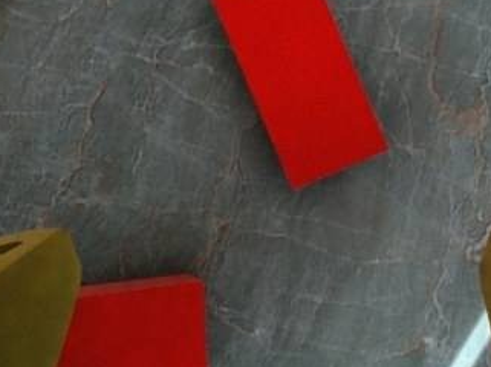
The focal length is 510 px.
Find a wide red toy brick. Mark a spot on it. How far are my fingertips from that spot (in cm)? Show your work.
Where the fingertips would meet: pixel (281, 229), depth ≈ 10.7 cm
Wide red toy brick: pixel (295, 16), depth ≈ 15.5 cm
Ahead = object depth - fingertip depth = 15.5 - 10.7 = 4.8 cm
Right of the fingertips ≈ 0.2 cm
Down from the fingertips ≈ -6.0 cm
Straight-line distance = √(ahead² + right² + down²) = √(4.8² + 0.2² + (-6.0)²) = 7.7 cm
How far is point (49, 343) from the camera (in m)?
0.09
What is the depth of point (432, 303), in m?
0.18
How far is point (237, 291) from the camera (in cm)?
17.7
